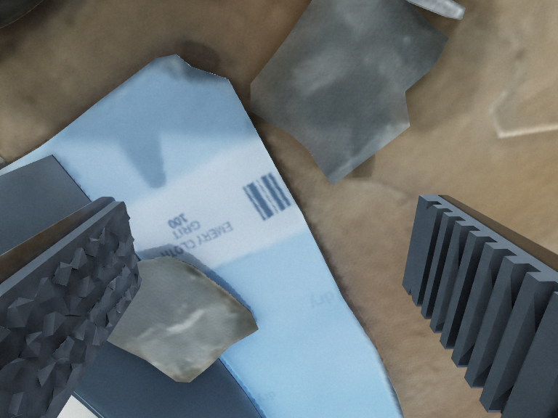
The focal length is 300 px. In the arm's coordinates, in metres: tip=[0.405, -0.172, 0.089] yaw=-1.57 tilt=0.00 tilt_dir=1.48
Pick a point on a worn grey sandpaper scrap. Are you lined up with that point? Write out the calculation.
Worn grey sandpaper scrap: pixel (176, 326)
Where the gripper would land: (275, 193)
Gap right in the image: about -0.039 m
Gap up in the image: about -0.056 m
Image right, in the arm's axes = (cos(yaw), sin(yaw)) = (cos(-1.57), sin(-1.57)) = (0.001, -1.000)
Image up, in the arm's axes = (-sin(yaw), cos(yaw)) = (1.000, 0.001)
Move = gap right * image right + gap up * image up = -0.039 * (0.001, -1.000) + (-0.056) * (1.000, 0.001) = (-0.056, 0.039) m
Target = tip + move = (0.405, -0.172) + (-0.056, 0.039) = (0.349, -0.133) m
Distance to move = sqrt((-0.056)^2 + 0.039^2) = 0.068 m
Lined up (within 0.02 m)? 0.068 >= 0.02, so no
